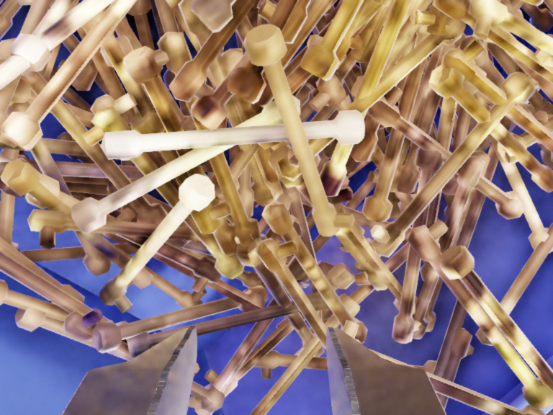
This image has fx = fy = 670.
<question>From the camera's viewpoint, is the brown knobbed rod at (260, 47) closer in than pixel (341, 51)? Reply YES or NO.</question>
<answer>YES</answer>
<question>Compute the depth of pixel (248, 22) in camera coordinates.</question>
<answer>Maybe 22.2 cm.</answer>
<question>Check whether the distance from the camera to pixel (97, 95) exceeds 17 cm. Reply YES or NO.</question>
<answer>YES</answer>
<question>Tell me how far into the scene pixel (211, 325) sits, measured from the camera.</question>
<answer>Around 26.3 cm.</answer>
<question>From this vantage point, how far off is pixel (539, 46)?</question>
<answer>It's roughly 22.9 cm from the lens.</answer>
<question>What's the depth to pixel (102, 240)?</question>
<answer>24.8 cm from the camera.</answer>
